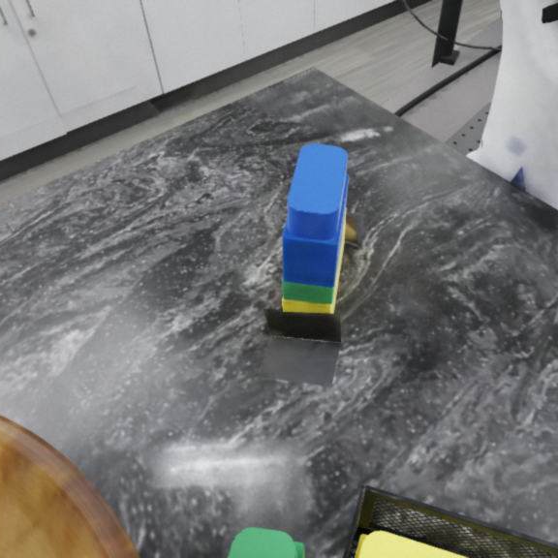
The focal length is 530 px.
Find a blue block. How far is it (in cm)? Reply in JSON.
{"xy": [326, 191], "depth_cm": 29.3}
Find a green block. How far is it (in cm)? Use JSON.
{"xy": [294, 292], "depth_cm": 33.2}
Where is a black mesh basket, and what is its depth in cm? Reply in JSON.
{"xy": [366, 493], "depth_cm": 24.7}
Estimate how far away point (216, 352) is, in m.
0.36
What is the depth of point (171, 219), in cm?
43.7
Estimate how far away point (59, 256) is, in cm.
40.7
